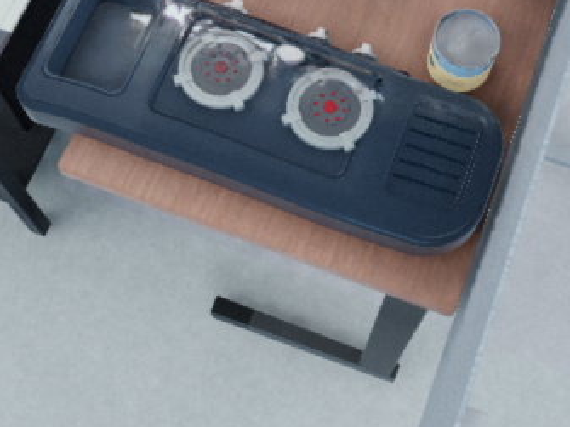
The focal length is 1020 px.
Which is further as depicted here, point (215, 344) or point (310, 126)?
point (215, 344)

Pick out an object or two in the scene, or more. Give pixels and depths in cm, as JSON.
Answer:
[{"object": "black toy stove", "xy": [227, 94], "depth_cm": 96.0}]

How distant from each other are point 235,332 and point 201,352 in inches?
2.39

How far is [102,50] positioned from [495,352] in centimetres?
88.0

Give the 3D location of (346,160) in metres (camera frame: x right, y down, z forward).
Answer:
(0.057, -0.049, 0.943)

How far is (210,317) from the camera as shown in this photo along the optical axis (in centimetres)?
163.3

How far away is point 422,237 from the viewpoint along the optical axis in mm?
917

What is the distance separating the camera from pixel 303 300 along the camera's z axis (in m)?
1.640

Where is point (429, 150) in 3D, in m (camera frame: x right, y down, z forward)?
(0.135, -0.059, 0.944)

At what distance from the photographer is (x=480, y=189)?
92.9 cm

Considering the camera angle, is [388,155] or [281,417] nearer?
[388,155]

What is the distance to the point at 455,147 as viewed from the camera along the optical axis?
946 millimetres

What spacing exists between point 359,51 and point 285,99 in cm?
9.1

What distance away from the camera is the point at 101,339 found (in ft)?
5.330

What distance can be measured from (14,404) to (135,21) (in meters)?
0.795

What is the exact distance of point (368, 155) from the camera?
3.085 ft

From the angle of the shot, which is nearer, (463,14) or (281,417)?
(463,14)

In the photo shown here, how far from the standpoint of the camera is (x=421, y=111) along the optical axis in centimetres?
95.8
